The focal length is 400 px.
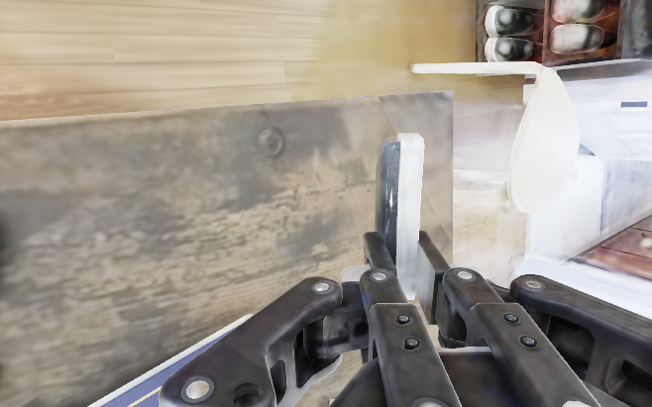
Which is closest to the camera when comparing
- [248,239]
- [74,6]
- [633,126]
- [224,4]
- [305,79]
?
[248,239]

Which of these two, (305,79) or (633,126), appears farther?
(633,126)

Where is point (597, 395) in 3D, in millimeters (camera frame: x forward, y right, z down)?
(82, 55, 39)

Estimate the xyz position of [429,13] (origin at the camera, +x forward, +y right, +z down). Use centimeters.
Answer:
(131.1, 33.8, -62.2)

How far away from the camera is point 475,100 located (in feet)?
4.98

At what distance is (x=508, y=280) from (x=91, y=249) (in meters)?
1.98

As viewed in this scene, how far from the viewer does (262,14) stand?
983 mm

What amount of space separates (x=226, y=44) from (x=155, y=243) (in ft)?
2.84

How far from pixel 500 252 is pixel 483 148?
505 mm

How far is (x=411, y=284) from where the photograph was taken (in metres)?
0.16

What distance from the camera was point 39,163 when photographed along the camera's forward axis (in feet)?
0.53

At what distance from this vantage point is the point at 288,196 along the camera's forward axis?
231mm

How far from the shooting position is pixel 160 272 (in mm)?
195

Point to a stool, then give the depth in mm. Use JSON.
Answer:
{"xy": [552, 165], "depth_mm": 973}

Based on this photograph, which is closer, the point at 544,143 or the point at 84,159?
the point at 84,159

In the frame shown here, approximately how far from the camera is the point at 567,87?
1.55 m

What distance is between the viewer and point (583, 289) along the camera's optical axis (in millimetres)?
1658

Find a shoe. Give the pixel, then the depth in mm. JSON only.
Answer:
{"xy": [580, 43], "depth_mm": 1267}

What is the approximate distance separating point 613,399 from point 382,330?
4.7 centimetres
